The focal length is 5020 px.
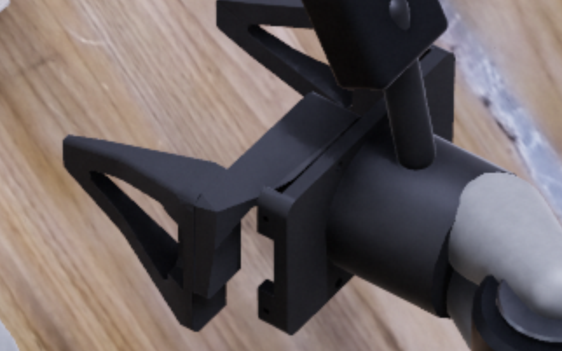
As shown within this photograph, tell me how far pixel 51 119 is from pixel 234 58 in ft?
0.316

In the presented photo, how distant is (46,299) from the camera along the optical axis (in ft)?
6.092

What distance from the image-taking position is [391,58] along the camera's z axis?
67.10 inches

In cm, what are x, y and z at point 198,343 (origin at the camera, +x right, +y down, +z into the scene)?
(-3.1, 6.3, 188.7)

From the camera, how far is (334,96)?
6.019ft

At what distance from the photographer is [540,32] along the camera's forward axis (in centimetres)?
205.5

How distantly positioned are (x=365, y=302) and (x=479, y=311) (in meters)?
0.246

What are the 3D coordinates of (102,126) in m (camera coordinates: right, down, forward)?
(-0.068, -0.019, 1.907)

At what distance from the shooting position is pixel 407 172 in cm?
174.2

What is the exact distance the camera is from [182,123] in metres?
1.930

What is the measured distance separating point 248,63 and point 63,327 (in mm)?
160

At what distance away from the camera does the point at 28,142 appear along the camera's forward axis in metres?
1.884

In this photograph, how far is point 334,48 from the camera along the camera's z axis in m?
1.705

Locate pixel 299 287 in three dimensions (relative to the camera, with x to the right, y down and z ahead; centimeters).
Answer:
(0.6, 3.9, 175.7)

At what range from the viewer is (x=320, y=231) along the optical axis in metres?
1.752
